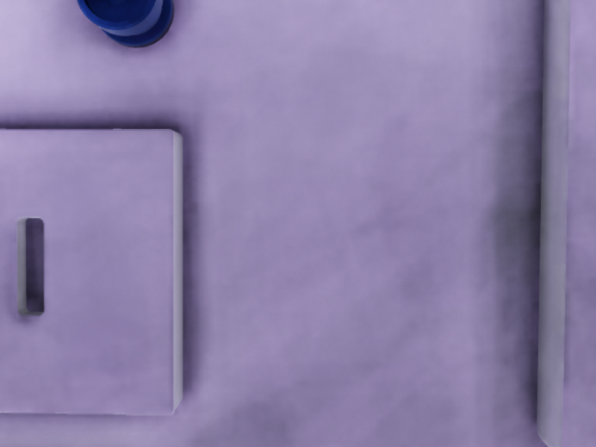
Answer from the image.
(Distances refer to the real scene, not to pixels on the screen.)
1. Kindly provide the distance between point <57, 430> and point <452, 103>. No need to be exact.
9 cm
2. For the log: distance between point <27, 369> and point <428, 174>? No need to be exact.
8 cm
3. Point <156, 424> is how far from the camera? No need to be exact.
14 cm
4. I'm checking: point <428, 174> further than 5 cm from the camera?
yes
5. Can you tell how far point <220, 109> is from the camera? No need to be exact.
13 cm
